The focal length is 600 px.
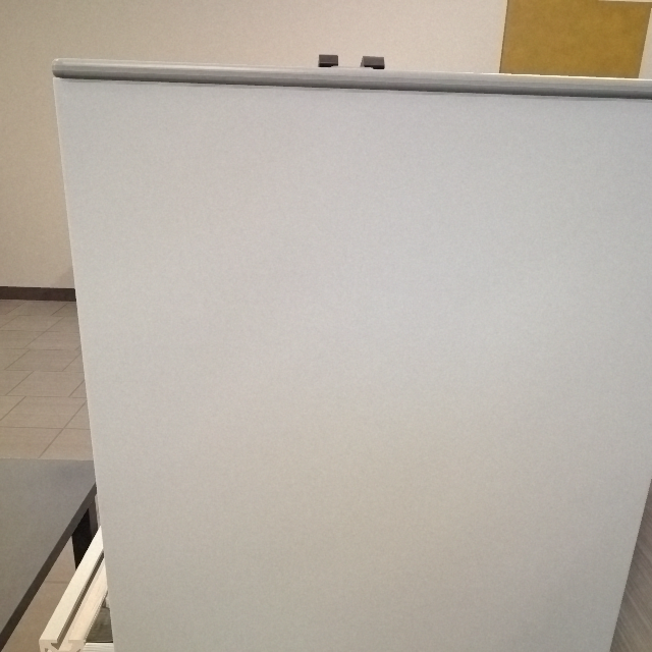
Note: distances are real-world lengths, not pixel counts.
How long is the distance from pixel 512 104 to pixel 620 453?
0.237 m

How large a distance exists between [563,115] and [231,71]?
0.597 ft

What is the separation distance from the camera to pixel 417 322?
368mm

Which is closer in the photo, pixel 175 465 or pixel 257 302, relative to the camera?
pixel 257 302

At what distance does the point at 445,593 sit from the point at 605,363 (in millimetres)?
201

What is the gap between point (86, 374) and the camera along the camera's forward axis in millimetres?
378

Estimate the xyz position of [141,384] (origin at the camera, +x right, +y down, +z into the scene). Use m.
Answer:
(-0.117, 0.037, 0.381)

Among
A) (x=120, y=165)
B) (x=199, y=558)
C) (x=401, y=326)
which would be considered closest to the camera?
(x=120, y=165)

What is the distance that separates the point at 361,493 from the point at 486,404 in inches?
4.08

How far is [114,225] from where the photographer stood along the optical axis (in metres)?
0.348

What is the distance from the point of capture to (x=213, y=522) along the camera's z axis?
1.360ft

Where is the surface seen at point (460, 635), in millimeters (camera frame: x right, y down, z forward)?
(101, 231, 448)

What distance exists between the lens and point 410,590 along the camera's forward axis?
434 mm

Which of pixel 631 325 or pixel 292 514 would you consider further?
pixel 292 514

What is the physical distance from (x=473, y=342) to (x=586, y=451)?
0.112 m

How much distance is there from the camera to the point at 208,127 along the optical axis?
0.330 m

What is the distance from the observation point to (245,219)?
0.347 m

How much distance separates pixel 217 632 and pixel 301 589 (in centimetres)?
7.4

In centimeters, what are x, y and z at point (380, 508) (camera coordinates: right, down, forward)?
(3.7, 12.5, 41.2)

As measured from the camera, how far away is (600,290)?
362 millimetres

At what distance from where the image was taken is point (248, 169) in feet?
1.108

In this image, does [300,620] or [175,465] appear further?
[300,620]

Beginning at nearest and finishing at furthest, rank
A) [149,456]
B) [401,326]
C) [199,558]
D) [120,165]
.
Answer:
[120,165]
[401,326]
[149,456]
[199,558]
